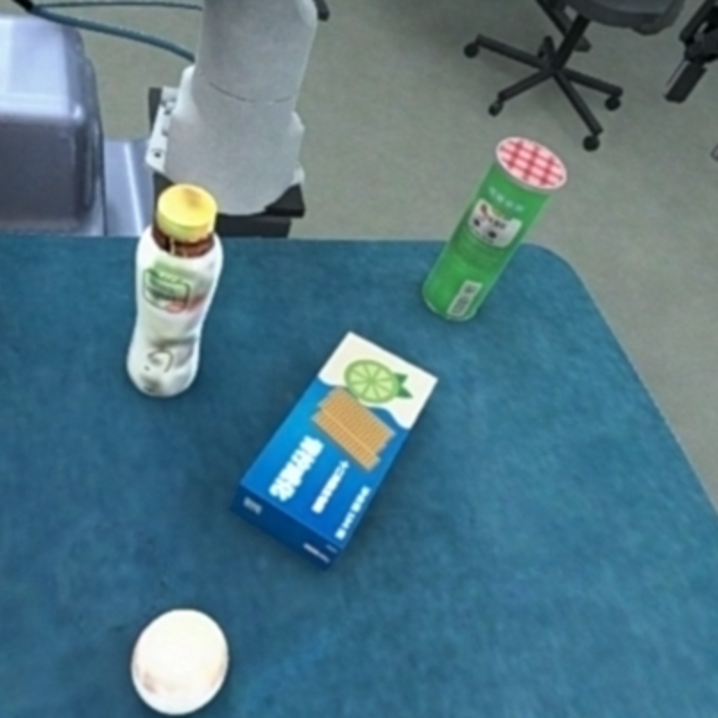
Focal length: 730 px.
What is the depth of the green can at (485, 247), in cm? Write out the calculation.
Actual size ~ 6.3 cm
Edges: (454, 230), (508, 260)
Size in the image = sqrt((508 - 454)**2 + (260 - 230)**2) = 62 px
Distance = focal length * actual size / size in the image = 730 * 6.3 / 62 = 74.2 cm
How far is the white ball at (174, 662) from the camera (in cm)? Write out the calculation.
Actual size ~ 6.1 cm
Edges: (132, 662), (227, 662)
Size in the image = 227 - 132 = 95 px
Distance = focal length * actual size / size in the image = 730 * 6.1 / 95 = 46.9 cm
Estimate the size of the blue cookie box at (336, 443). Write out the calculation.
Actual size ~ 20.3 cm
Edges: (275, 540), (393, 355)
Size in the image = sqrt((393 - 275)**2 + (540 - 355)**2) = 219 px
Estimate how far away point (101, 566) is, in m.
0.547
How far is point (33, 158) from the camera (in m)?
0.846
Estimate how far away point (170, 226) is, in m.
0.508
